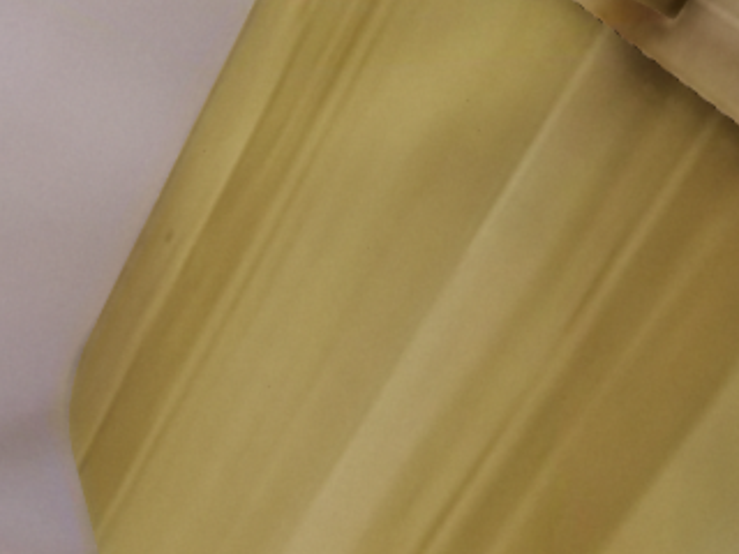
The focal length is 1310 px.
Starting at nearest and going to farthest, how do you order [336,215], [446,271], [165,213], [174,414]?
[446,271], [336,215], [174,414], [165,213]

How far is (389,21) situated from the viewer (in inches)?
15.41

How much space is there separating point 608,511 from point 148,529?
0.22 meters

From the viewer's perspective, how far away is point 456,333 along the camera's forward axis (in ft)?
1.08

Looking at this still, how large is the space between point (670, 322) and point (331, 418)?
0.417 feet

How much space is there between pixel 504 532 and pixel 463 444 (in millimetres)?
27

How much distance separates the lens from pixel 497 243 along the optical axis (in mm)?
322

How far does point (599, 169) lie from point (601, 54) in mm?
29

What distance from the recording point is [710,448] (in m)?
0.25

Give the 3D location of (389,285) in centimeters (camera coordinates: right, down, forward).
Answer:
(0.5, 0.2, 35.9)

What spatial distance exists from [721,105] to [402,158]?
129 millimetres

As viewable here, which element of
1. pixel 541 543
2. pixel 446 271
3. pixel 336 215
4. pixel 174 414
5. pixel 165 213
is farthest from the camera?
pixel 165 213

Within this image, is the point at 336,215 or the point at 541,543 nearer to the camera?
the point at 541,543

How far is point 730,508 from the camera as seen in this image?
244mm

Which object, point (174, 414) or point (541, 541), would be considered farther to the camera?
point (174, 414)

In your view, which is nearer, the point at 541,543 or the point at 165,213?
the point at 541,543

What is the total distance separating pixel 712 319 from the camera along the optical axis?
25.8 cm

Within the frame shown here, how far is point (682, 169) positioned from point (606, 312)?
3.5 cm

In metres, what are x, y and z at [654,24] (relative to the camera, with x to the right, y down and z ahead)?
(0.060, -0.054, 0.275)

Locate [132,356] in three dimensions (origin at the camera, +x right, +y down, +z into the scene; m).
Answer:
(-0.088, 0.029, 0.492)

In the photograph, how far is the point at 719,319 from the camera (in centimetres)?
25.7

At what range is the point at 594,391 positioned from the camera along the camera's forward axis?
282 millimetres

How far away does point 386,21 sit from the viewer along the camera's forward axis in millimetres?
393
